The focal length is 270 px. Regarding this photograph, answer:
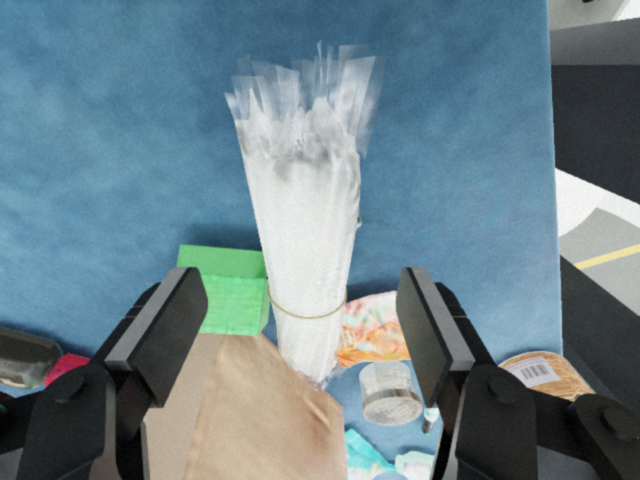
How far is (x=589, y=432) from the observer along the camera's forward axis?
0.049 m

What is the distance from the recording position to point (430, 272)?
22.3 cm

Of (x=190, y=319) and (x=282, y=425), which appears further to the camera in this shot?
(x=282, y=425)

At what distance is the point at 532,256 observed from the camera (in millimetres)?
215

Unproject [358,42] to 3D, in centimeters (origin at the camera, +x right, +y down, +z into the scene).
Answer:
(2.0, -10.2, 13.9)

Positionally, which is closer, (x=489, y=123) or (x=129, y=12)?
(x=129, y=12)

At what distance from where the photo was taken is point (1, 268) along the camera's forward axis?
216 millimetres

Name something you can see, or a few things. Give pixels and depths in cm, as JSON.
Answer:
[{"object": "white straws", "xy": [288, 175], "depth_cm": 10.6}, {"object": "small round clear container", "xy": [394, 371], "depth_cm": 27.6}]

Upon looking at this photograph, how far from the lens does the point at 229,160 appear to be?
0.171 meters

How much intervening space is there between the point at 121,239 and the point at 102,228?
0.046 feet

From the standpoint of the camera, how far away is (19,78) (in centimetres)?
14.6

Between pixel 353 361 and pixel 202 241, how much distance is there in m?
0.163

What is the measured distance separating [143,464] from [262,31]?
0.569 feet

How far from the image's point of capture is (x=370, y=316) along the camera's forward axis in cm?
21.6

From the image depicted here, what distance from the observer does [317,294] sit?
155 millimetres

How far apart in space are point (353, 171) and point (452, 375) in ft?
0.279

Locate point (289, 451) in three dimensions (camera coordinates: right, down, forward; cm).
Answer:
(-2.5, 17.5, 22.3)

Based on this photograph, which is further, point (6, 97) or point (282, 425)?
point (282, 425)
